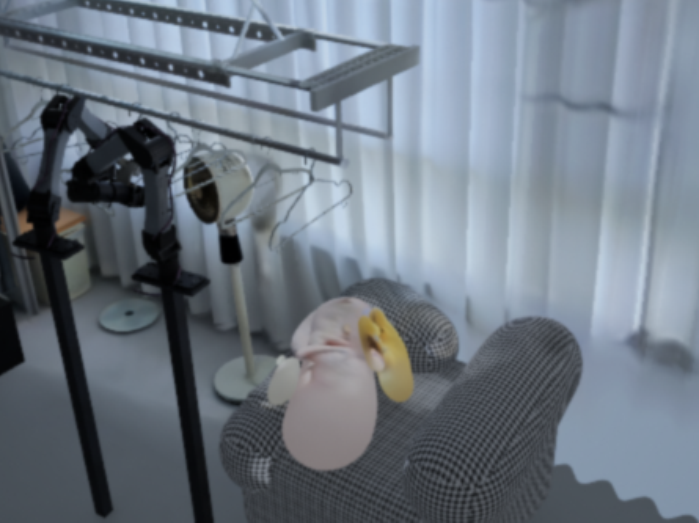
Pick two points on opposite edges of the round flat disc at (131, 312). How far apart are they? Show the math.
Real size ~ 28.6 cm
Opposite edges: (99, 319), (160, 307)
Apparent size = sqrt((160 - 99)**2 + (319 - 307)**2) = 62 px
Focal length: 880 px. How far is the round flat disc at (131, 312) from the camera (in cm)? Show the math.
Distance from the camera = focal length * real size / apparent size = 880 * 28.6 / 62 = 405.9 cm
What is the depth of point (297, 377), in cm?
272.9
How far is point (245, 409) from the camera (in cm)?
281.1
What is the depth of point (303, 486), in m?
2.653
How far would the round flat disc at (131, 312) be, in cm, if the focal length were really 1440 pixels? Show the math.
Distance from the camera = focal length * real size / apparent size = 1440 * 28.6 / 62 = 664.3 cm
